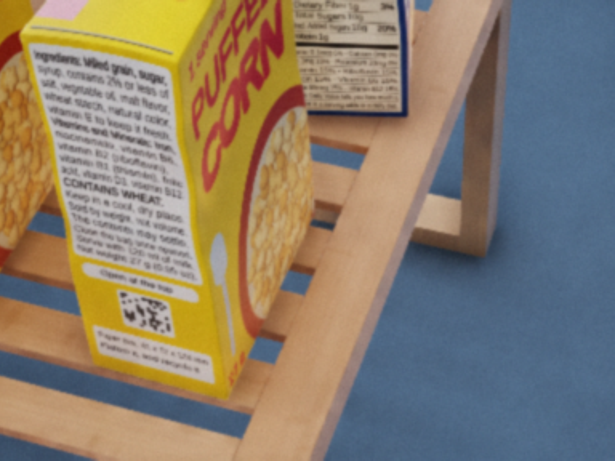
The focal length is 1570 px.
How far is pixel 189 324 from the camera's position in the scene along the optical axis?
419 millimetres

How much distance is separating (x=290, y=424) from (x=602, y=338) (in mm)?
260

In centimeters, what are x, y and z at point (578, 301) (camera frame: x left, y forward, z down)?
(-11.7, 67.4, 3.1)

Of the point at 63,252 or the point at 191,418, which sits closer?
the point at 63,252

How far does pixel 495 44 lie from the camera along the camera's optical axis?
0.598 meters

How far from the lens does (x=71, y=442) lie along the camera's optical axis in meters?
0.435

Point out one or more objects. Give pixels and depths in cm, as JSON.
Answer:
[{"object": "wooden slatted shelf", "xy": [473, 31], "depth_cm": 54.0}, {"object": "yellow cereal box", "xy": [207, 202], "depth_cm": 39.3}]

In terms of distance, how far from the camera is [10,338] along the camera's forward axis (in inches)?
18.10

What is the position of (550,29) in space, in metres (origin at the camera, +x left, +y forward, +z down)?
(-0.123, 0.791, -0.102)

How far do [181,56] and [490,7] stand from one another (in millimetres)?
226

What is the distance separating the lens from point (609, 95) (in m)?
0.758

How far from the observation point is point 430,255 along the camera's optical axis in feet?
2.281

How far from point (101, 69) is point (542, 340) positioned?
349 mm

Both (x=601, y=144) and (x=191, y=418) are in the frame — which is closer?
(x=191, y=418)

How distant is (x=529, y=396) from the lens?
2.109 ft

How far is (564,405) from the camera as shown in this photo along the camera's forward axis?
2.096ft

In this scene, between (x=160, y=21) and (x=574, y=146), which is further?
(x=574, y=146)

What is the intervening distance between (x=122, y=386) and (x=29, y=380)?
0.040 m
